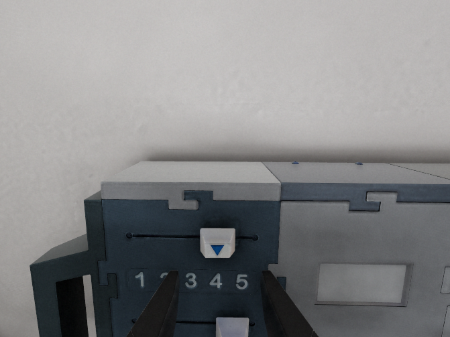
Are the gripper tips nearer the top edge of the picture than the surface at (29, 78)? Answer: no
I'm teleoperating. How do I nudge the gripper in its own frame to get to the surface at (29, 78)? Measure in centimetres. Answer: 15.8 left, 6.8 up and 14.5 forward
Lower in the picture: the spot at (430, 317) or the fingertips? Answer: the spot at (430, 317)
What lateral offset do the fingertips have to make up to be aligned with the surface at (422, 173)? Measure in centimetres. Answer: 13.1 right
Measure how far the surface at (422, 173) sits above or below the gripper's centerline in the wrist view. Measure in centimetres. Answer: 2.4 up
